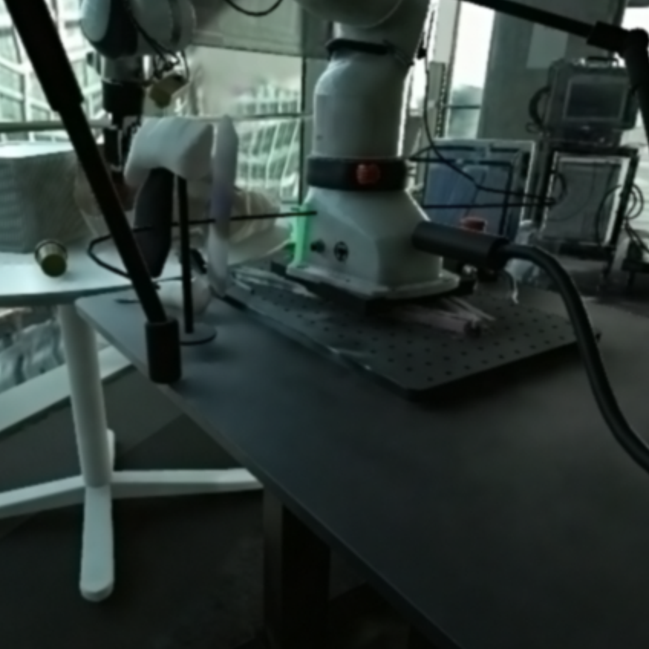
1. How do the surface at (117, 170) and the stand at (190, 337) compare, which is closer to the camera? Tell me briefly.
Closer: the stand at (190, 337)
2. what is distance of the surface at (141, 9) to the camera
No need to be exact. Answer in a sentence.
I'd say 34 in.
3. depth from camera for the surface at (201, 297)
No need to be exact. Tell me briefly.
About 29 in from the camera.
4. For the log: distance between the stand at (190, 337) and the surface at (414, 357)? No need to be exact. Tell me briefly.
Around 9 in, point to point.
